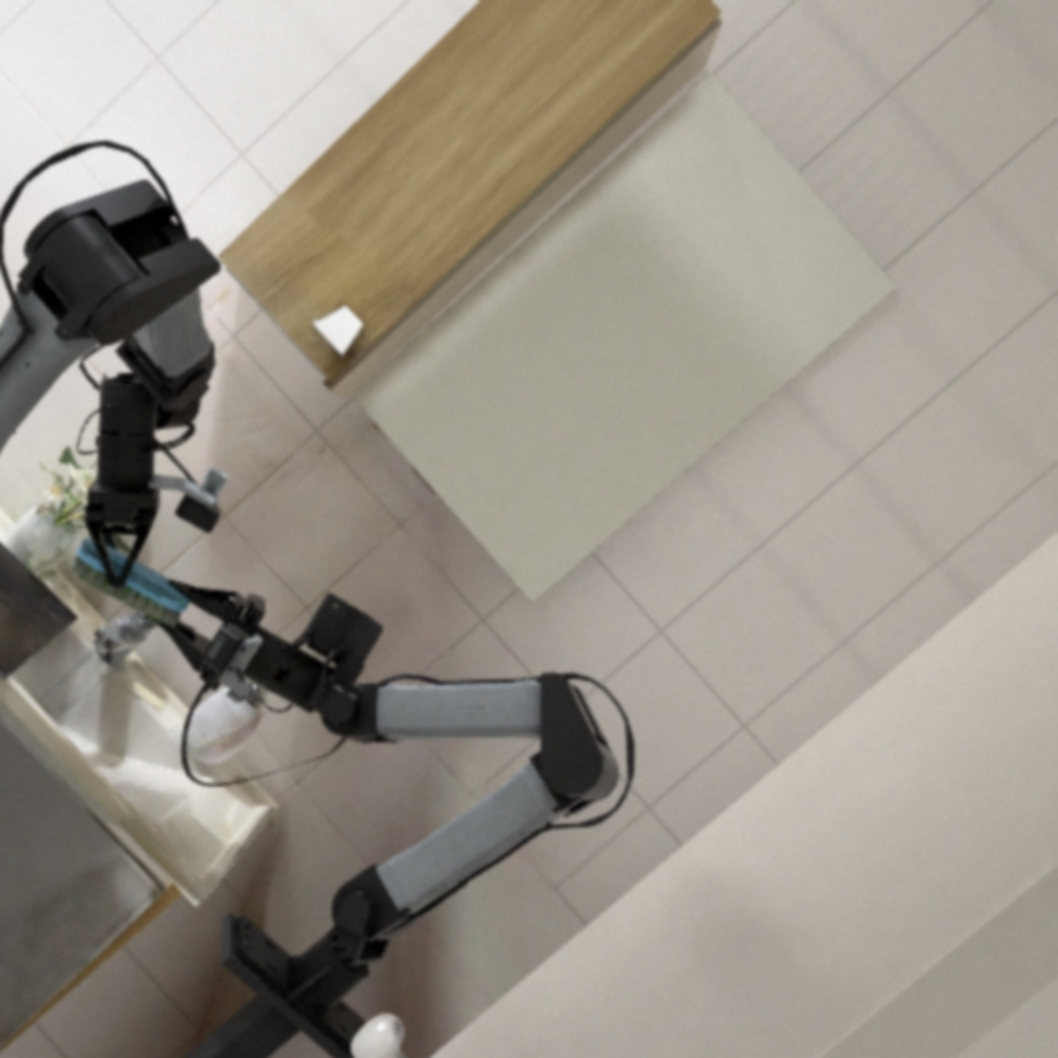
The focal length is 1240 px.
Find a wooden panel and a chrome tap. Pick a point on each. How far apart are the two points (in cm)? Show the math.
Wooden panel: pixel (488, 127), depth ≈ 142.2 cm
Chrome tap: pixel (131, 635), depth ≈ 151.0 cm
Difference across the image ≈ 72.5 cm
Depth difference = 151.0 - 142.2 = 8.8 cm
Straight-line distance = sqrt(difference across the image^2 + depth difference^2) = sqrt(72.5^2 + 8.8^2) = 73.0 cm
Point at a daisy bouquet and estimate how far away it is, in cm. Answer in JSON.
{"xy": [88, 477], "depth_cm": 150.0}
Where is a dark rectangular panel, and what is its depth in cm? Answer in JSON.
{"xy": [14, 610], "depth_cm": 139.9}
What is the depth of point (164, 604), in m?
1.29
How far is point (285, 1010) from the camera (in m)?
1.25
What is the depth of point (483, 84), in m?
1.42
